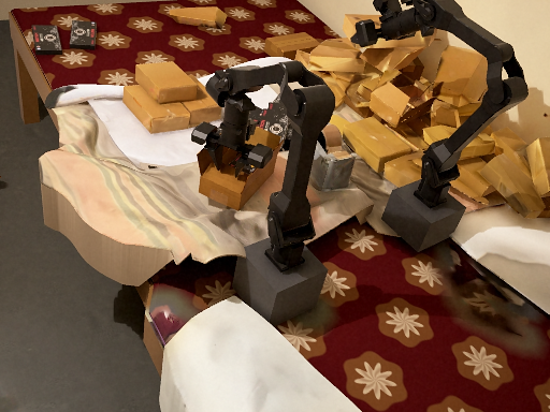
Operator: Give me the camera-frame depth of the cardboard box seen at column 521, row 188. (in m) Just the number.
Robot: 1.65
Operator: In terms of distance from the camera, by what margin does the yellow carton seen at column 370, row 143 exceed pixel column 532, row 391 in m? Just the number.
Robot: 0.48
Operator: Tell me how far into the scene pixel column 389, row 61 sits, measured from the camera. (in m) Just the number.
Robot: 1.99
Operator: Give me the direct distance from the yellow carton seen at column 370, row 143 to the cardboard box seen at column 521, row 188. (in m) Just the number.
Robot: 0.44
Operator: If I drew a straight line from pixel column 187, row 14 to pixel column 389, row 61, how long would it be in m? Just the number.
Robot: 0.84
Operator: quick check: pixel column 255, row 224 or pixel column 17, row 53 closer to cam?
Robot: pixel column 255, row 224
